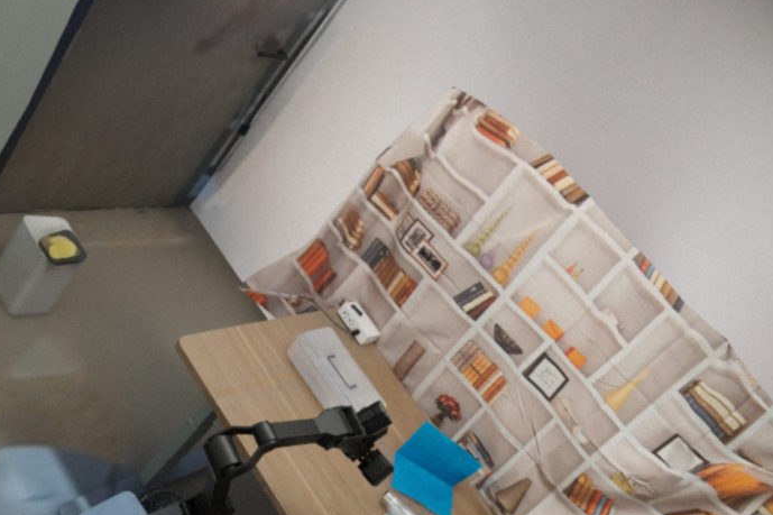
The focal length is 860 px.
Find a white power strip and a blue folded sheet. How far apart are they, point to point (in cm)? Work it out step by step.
White power strip: pixel (364, 329), depth ≈ 271.0 cm
Blue folded sheet: pixel (433, 474), depth ≈ 253.6 cm
Difference across the image ≈ 47.3 cm
Depth difference = 271.0 - 253.6 = 17.4 cm
Total distance = √(difference across the image² + depth difference²) = √(47.3² + 17.4²) = 50.4 cm
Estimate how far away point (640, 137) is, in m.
2.912
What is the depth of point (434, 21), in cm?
328.0
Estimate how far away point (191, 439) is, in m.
2.773
